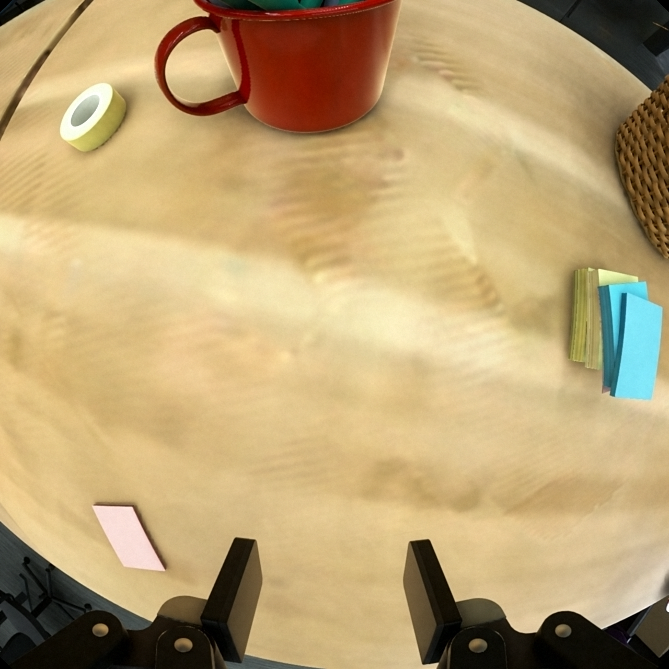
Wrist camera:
For the fingers to point right at the wicker basket seen at 647,159, the wrist-cam view says move up.
The lateral offset of the red mug seen at 298,84 from the gripper fingertips is 1.3 centimeters left.
Of the two candidates, the spot at pixel 244,67 and the spot at pixel 481,554, the one nearest the TCP is the spot at pixel 481,554.
The lateral and vertical move bringing the gripper in line with the spot at pixel 196,90 is 8.2 centimeters left and 21.6 centimeters up.
In the left-right direction, the wicker basket seen at 647,159 is displaced from the claw by 19.8 centimeters right.
The end-effector-frame vertical offset from the gripper line to the red mug seen at 298,84 comes out to 17.2 centimeters up.
